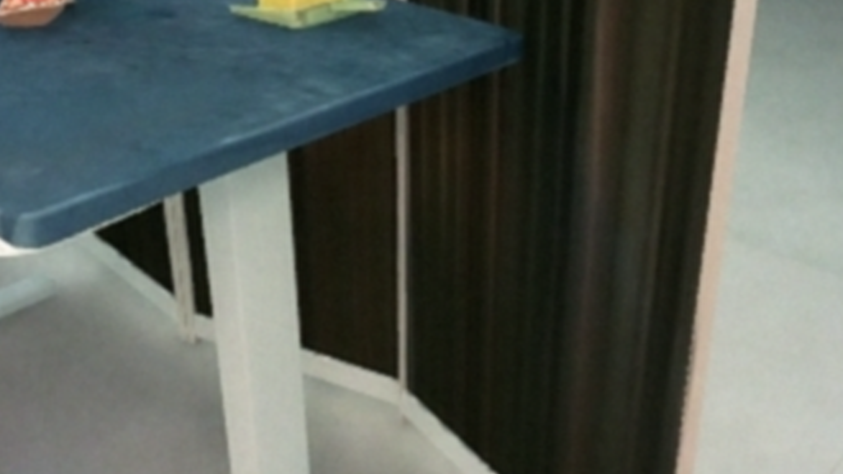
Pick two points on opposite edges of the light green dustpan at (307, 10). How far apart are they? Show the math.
Physical size ≈ 14.7 cm
Opposite edges: (259, 17), (386, 0)
Apparent size = √((386 - 259)² + (17 - 0)²) = 128 px
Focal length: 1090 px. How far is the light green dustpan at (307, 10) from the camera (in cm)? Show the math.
Distance = focal length · physical size / apparent size = 1090 · 14.7 / 128 = 125.2 cm
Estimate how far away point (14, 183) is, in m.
0.823
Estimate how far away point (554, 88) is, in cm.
120.9
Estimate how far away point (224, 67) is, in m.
1.070
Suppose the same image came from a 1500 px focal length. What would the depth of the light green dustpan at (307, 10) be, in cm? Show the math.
Distance = focal length · physical size / apparent size = 1500 · 14.7 / 128 = 172.3 cm
